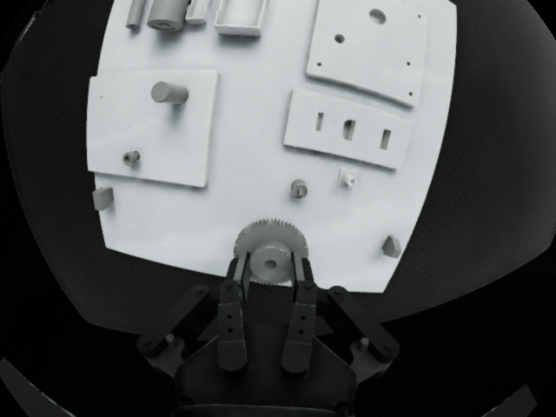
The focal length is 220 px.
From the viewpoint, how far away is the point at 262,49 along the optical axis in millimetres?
161

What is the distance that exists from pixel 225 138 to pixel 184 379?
0.183 metres

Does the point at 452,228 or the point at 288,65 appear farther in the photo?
the point at 452,228

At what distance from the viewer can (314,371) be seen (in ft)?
0.259

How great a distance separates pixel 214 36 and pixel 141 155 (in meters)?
0.130

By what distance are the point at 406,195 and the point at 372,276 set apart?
4.27 inches

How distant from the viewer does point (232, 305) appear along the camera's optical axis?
0.363ft

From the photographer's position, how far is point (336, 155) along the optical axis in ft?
0.649

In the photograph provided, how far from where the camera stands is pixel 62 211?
0.750 feet

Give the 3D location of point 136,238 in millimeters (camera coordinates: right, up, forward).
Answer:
(-172, -37, 234)

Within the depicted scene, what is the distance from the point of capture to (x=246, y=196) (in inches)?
8.42

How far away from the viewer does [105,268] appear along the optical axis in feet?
0.870

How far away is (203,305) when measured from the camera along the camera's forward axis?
0.408 feet

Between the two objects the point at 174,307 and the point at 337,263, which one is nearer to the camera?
the point at 174,307

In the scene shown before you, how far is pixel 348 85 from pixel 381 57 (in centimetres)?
4.3

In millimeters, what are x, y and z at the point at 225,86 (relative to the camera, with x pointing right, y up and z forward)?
(-46, 108, 174)

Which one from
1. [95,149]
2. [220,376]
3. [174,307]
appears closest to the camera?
[220,376]
